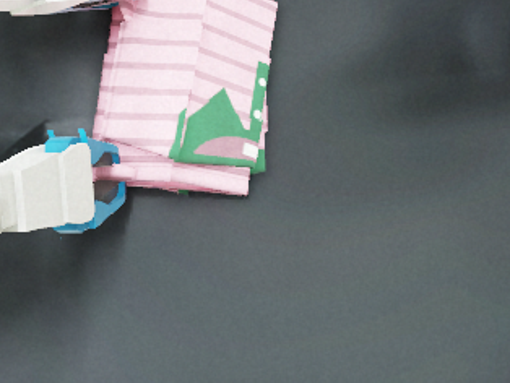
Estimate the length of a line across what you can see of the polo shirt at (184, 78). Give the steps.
True size ≈ 17.1 cm
Edge pixels: (102, 71), (266, 85)
Size in pixels = √((266 − 102)² + (85 − 71)²) = 165 px
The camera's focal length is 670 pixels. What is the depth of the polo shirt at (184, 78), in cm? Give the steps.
Distance = focal length × true size ÷ size in pixels = 670 × 17.1 ÷ 165 = 69.4 cm
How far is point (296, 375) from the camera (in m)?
0.63
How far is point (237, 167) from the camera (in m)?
0.67
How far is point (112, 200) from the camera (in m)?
0.64
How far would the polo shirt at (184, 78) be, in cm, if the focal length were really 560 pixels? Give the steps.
Distance = focal length × true size ÷ size in pixels = 560 × 17.1 ÷ 165 = 58.0 cm
